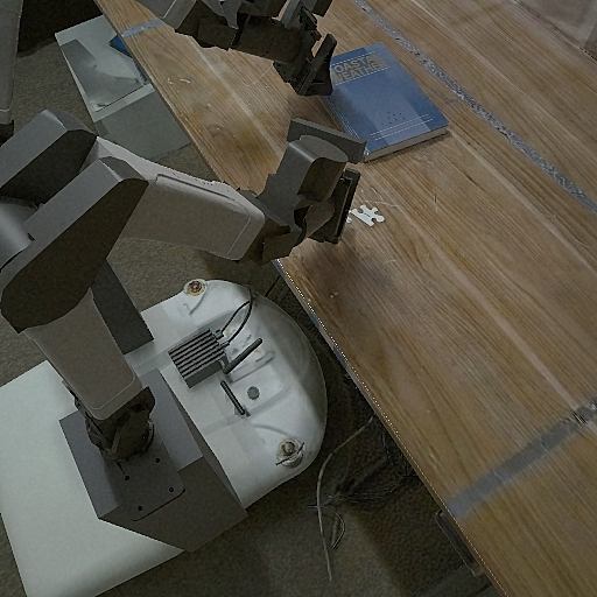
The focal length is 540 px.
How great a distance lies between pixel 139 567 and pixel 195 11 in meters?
1.095

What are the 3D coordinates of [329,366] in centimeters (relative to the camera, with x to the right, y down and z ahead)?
(9.5, 21.0, 165.2)

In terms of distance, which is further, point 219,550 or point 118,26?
point 219,550

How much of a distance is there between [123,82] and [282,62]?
4.009 ft

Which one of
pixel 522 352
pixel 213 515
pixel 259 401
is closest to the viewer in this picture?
pixel 522 352

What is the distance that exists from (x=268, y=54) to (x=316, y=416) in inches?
32.37

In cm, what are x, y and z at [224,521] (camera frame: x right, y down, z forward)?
(-15.0, 45.1, 108.2)

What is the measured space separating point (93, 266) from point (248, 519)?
1.242m

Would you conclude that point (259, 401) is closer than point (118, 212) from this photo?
No

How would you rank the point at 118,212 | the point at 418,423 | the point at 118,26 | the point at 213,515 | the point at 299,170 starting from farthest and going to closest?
the point at 118,26 → the point at 213,515 → the point at 418,423 → the point at 299,170 → the point at 118,212

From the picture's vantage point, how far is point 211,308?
1428mm

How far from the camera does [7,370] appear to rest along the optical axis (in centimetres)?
166.3

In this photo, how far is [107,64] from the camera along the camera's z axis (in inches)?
74.62

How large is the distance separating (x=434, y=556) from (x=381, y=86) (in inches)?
45.42

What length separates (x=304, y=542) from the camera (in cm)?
141.3

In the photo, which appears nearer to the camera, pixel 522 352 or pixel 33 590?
pixel 522 352

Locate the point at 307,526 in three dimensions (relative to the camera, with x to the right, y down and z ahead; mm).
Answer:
(23, 609, 1432)

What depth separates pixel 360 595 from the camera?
4.436 ft

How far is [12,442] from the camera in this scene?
1.263 m

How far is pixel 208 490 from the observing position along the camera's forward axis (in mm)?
817

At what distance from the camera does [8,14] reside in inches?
25.52

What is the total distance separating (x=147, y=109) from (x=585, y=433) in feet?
5.590

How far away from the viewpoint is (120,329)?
1.268 metres
